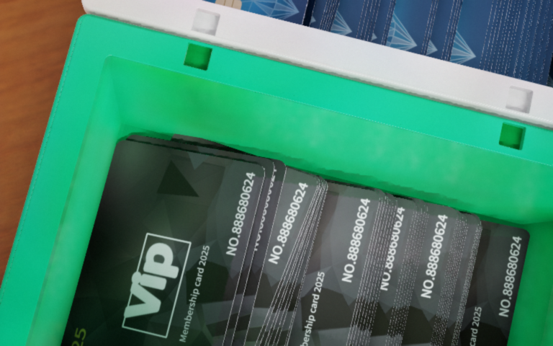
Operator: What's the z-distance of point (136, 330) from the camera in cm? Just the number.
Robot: 34.0
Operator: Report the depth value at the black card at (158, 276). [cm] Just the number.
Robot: 34.3
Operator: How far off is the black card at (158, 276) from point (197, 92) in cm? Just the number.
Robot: 7.1
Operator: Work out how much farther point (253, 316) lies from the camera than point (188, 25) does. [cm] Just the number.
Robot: 4.6
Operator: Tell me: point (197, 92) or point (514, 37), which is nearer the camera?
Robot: point (197, 92)
